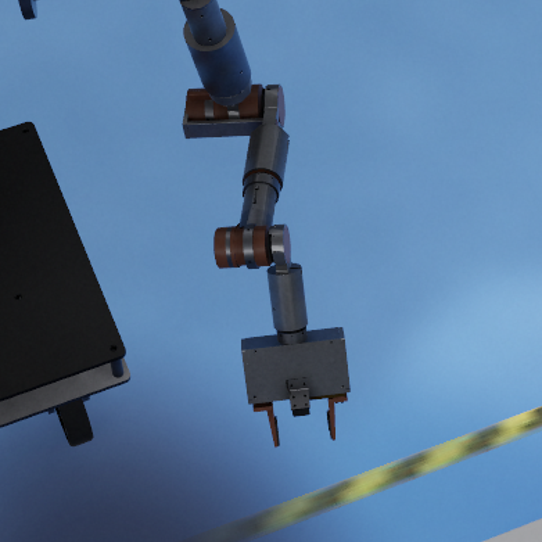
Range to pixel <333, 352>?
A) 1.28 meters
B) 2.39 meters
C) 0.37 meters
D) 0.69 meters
B) 2.39 meters

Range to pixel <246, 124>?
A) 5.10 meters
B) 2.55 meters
B) 2.55 meters

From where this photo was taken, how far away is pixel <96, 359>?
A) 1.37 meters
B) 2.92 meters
B) 2.92 meters

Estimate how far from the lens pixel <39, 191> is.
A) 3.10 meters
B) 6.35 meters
A) 3.10 meters

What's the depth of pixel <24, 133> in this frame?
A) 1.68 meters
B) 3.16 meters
B) 3.16 meters

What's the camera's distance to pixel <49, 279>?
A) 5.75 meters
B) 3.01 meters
B) 3.01 meters

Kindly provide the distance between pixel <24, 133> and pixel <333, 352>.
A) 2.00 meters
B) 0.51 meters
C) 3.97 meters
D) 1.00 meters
D) 1.00 meters

